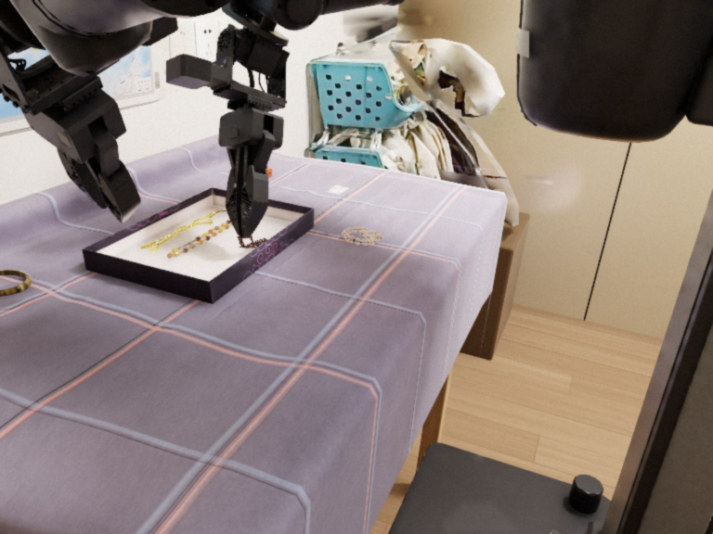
what is distance of the pale pink bead strand at (376, 236) to the camera
I need it in millimetres. Format: JSON
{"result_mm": 1010}
the depth at the spot at pixel (232, 217)? I need it in millimetres. Format: JSON
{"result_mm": 909}
Find the depth of the yellow bead necklace at (152, 246). I need it in millimetres. Format: JSON
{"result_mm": 904}
Let me know the depth of the mixed colour bead necklace at (217, 228). I need it in millimetres. Format: JSON
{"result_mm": 990}
